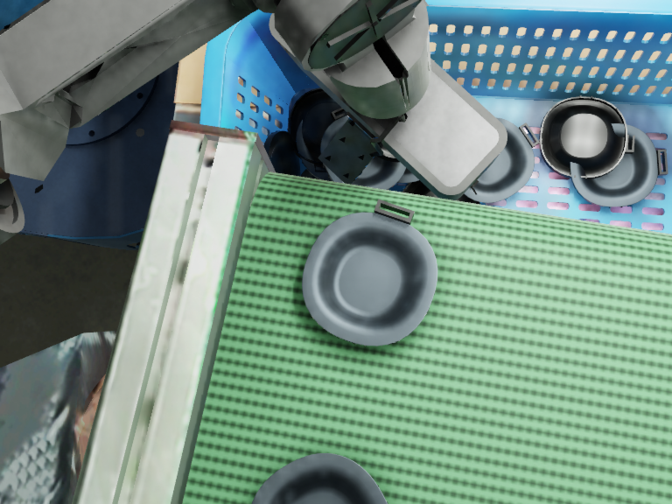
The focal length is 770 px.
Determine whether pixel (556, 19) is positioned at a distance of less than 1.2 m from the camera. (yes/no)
Yes
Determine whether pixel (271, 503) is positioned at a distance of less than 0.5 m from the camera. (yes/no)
Yes
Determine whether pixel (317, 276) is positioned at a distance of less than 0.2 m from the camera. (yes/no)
No
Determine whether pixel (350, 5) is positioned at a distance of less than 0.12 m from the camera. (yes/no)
No
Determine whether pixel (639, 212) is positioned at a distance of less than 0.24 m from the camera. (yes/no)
No
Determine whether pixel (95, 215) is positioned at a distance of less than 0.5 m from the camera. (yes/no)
No
